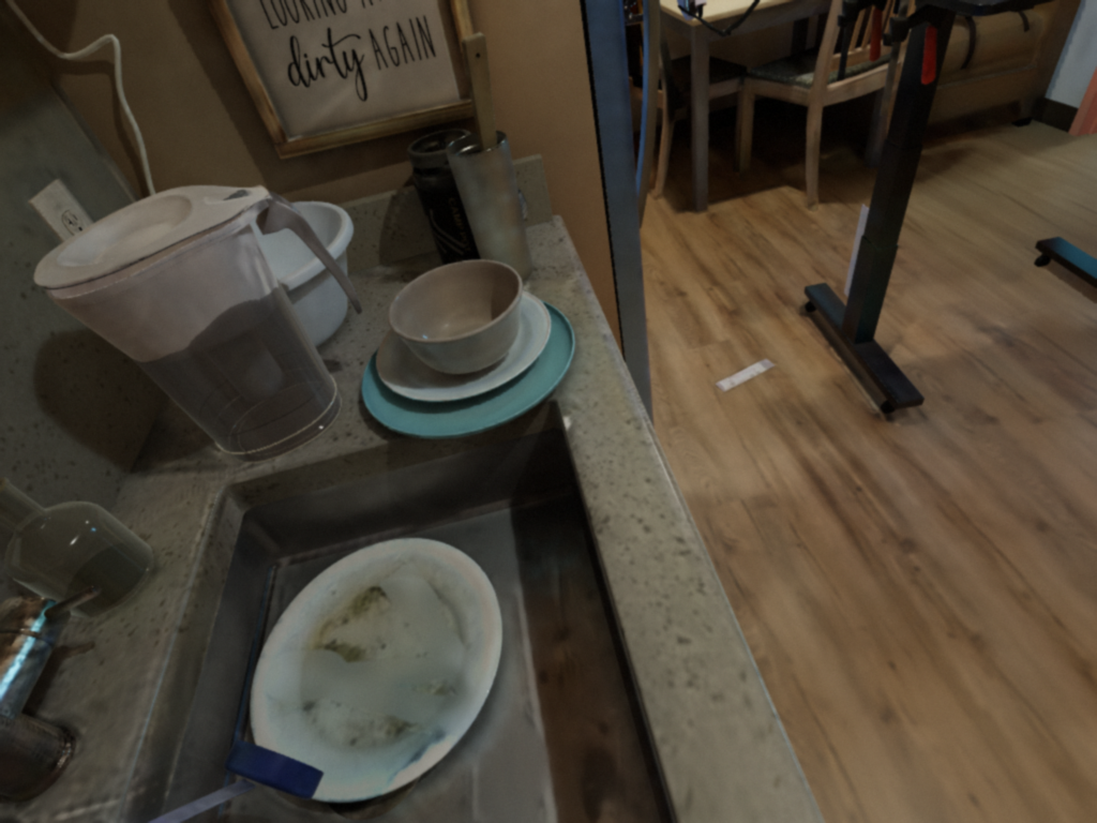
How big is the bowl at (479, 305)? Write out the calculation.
Actual size ≈ 15.3 cm
Edge pixels: (387, 316), (520, 316)
Apparent size = 520 - 387 = 133 px
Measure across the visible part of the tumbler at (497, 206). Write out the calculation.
Actual size ≈ 7.5 cm
Edge pixels: (466, 215), (520, 201)
Apparent size = sqrt((520 - 466)^2 + (215 - 201)^2) = 56 px
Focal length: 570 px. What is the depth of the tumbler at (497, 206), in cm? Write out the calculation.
Distance from the camera = focal length * actual size / apparent size = 570 * 7.5 / 56 = 76.3 cm
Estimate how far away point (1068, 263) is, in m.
1.821
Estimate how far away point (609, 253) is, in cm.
102.5
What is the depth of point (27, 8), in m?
0.685
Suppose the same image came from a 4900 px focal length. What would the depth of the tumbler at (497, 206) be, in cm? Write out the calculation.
Distance from the camera = focal length * actual size / apparent size = 4900 * 7.5 / 56 = 656.2 cm
